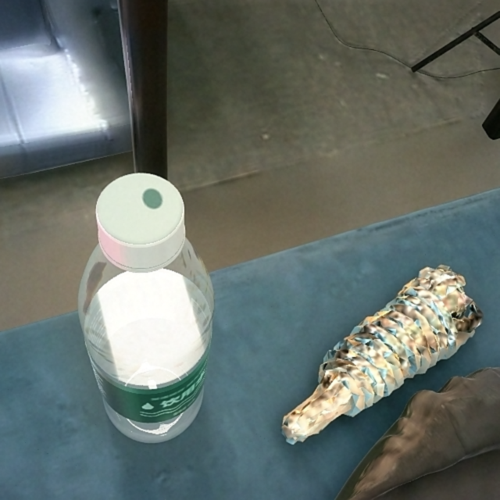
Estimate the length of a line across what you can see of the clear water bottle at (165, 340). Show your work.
Physical size ≈ 5.8 cm
Edges: (86, 346), (211, 337)
Size in the image = √((211 − 86)² + (346 − 337)²) = 125 px
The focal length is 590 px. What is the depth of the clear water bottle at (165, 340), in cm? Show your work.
Distance = focal length × physical size ÷ size in the image = 590 × 5.8 ÷ 125 = 27.4 cm
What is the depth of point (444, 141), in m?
1.539
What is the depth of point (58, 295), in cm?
122.0
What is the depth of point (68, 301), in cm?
121.6
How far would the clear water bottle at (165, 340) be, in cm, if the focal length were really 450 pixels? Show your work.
Distance = focal length × physical size ÷ size in the image = 450 × 5.8 ÷ 125 = 20.9 cm
